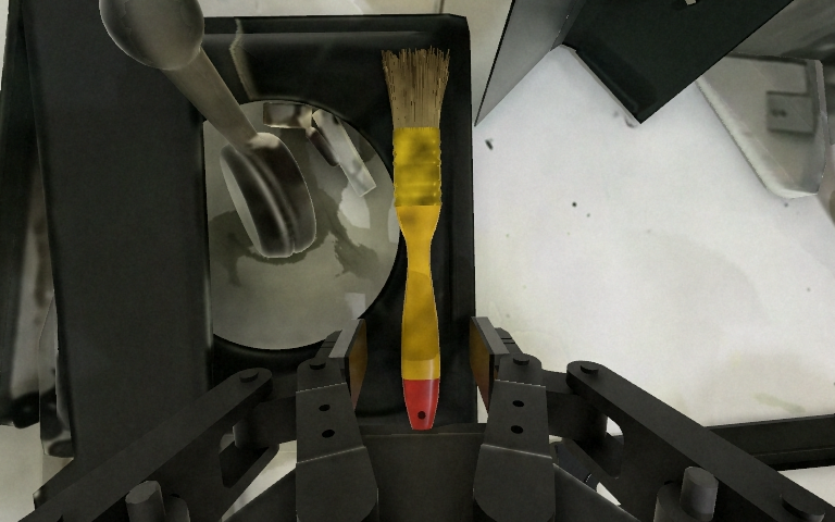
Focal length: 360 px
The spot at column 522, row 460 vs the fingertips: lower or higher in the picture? In the picture, the spot at column 522, row 460 appears lower than the fingertips.
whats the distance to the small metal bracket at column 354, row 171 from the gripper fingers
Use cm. That's about 11.0 cm.
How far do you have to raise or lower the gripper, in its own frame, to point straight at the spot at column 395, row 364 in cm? Jog 1.3 cm down.
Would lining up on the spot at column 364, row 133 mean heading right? no
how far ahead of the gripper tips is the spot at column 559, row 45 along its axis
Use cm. 9.4 cm from the fingertips.
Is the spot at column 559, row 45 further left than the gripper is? no
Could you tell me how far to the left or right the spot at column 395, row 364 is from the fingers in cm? I'd say 1.0 cm left.
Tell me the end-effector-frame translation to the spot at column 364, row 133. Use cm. Move 2.4 cm left, 8.7 cm up and 3.3 cm forward.
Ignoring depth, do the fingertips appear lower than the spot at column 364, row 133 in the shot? Yes.
